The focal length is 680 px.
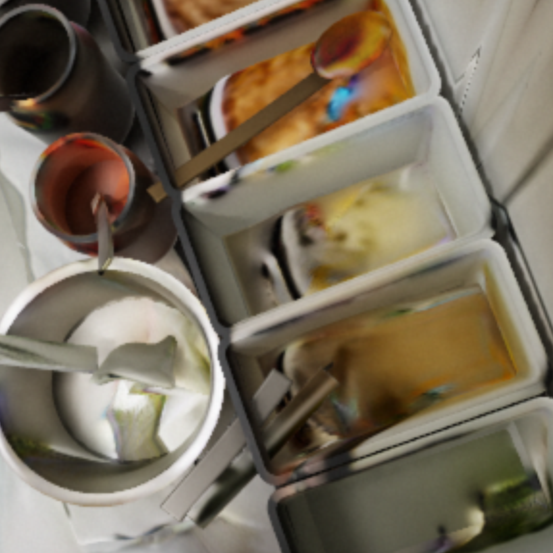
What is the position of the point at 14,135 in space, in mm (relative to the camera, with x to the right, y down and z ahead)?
(-169, -89, 444)

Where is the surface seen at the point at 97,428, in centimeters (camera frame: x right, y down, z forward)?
(-10.2, 8.8, 38.0)

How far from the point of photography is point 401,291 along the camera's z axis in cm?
33.7

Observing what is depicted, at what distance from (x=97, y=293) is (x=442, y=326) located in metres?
0.182

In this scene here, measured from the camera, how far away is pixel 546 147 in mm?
247

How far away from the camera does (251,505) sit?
0.399 m

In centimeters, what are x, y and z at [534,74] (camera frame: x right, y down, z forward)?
(8.7, -6.7, 23.6)

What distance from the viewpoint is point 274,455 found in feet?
1.050

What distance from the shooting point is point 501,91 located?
0.272m

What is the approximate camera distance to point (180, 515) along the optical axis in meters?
0.315

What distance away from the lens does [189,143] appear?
373 mm

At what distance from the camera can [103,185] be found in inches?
15.46

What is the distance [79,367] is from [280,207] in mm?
138

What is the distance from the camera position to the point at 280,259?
36.3cm
